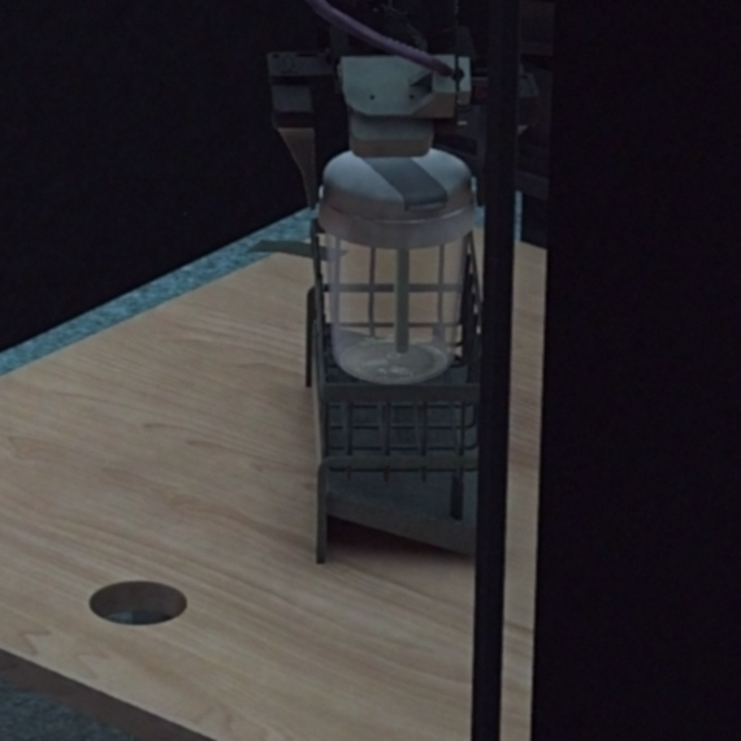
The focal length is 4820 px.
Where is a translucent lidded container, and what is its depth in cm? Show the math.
Pixel: (381, 343)
Edge pixels: (330, 307), (460, 309)
Size in the image = √((460 - 330)² + (309 - 307)²) = 130 px
Physical size ≈ 7.0 cm
Depth = focal length · physical size / size in the image = 4820 · 7.0 / 130 = 259.5 cm
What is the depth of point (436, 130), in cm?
245.8
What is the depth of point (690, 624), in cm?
116.6
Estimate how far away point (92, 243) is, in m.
3.899
